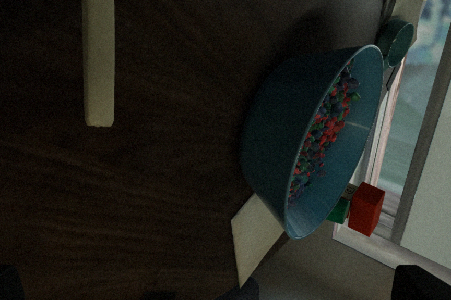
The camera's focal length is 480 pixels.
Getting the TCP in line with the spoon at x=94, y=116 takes four centimetres to the left and one centimetre up.
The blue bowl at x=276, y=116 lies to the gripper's right.
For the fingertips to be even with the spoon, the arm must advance seven centimetres.
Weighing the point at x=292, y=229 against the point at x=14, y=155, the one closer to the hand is the point at x=14, y=155.
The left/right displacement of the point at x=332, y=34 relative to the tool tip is eight centimetres to the right.
